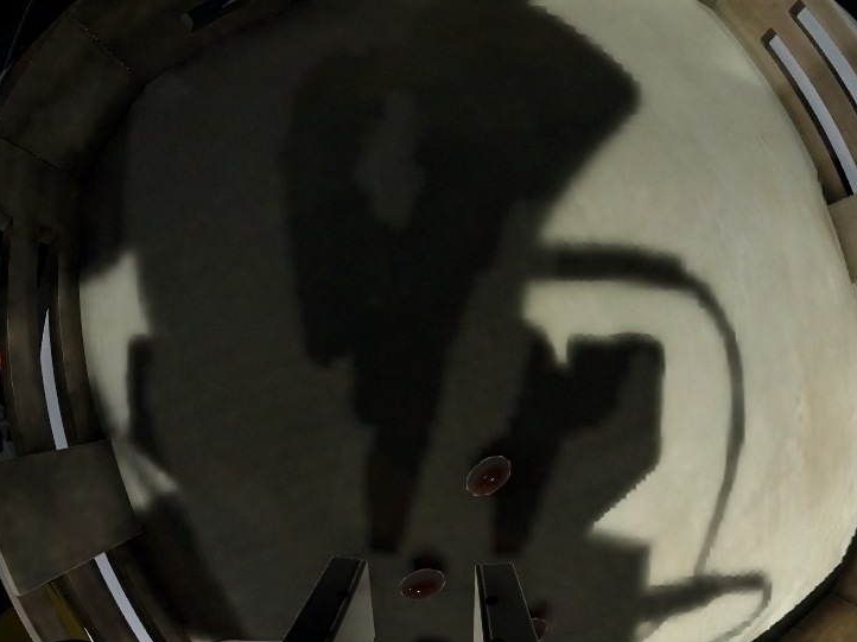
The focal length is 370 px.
pointing at the surface at (211,573): required horizontal and vertical move
[A] 61 millimeters left, then 11 millimeters down
[B] 61 millimeters right, then 11 millimeters down
Answer: A
pointing at the surface at (338,74): required horizontal and vertical move
[A] 25 millimeters left, then 128 millimeters down
[B] 25 millimeters right, then 128 millimeters down
[C] 25 millimeters right, then 128 millimeters up
[D] 25 millimeters left, then 128 millimeters up
Answer: D
In this wrist-cam shot, is the surface at (642,571) right of the fingers?
[A] Yes
[B] No
Answer: A
Distance from the end of the fingers to the softgel near (410,586), please. (in millimetres)
Answer: 8 millimeters
